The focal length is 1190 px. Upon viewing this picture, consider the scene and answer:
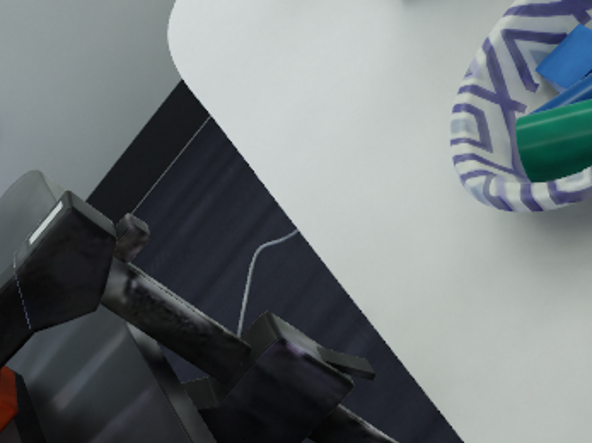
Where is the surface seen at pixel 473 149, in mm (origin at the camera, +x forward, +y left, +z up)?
(517, -77, 32)

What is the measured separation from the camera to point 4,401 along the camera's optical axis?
398mm

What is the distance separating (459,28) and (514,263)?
19.2 cm

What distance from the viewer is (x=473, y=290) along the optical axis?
1.711ft

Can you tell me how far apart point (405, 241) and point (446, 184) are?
3.4cm

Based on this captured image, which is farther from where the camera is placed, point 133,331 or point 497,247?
point 497,247

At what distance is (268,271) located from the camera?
7.328 ft

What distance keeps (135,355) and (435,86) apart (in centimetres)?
30.3

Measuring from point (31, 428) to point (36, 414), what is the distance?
0.054ft

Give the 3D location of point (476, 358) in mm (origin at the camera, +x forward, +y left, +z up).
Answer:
(496, -75, -57)

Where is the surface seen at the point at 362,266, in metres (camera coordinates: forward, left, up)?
(0.596, -0.033, -0.022)

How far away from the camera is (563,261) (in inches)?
19.24

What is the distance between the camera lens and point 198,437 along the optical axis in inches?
13.68

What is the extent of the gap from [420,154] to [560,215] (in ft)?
0.403

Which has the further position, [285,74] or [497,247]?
[285,74]

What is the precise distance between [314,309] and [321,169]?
137.6cm

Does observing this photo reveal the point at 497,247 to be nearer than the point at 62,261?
No

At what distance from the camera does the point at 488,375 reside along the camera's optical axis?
48.5 cm

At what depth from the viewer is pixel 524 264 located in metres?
0.506

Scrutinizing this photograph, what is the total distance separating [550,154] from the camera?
0.465 metres

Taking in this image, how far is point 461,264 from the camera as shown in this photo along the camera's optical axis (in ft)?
1.764

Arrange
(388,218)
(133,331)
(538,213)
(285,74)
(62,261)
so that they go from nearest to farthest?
1. (62,261)
2. (133,331)
3. (538,213)
4. (388,218)
5. (285,74)

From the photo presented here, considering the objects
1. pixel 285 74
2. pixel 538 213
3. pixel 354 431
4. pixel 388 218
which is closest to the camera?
pixel 354 431
